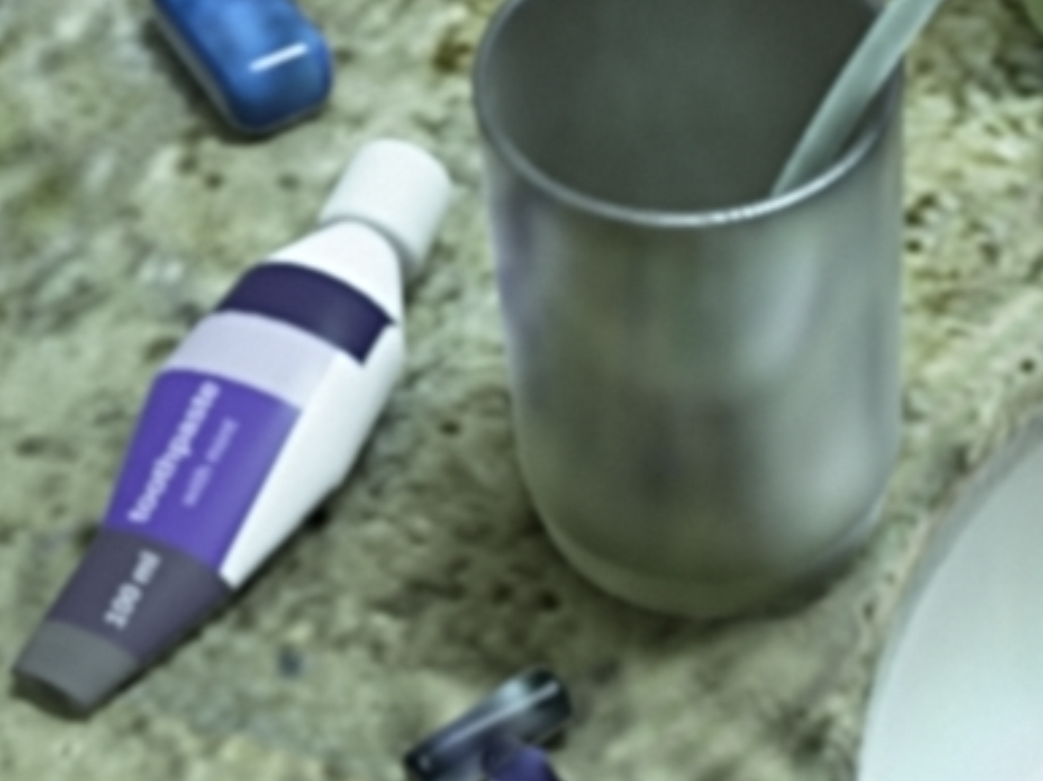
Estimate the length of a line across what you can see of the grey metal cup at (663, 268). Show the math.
Physical size ≈ 7.1 cm
Edges: (495, 268), (901, 268)
Size in pixels = 901 - 495 = 406 px
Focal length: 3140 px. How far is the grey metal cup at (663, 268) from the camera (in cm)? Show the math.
Depth = focal length * physical size / size in pixels = 3140 * 7.1 / 406 = 54.9 cm
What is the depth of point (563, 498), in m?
0.583
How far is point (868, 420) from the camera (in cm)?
57.0
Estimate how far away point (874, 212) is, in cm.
53.0
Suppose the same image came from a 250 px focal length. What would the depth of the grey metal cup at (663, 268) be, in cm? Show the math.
Depth = focal length * physical size / size in pixels = 250 * 7.1 / 406 = 4.4 cm
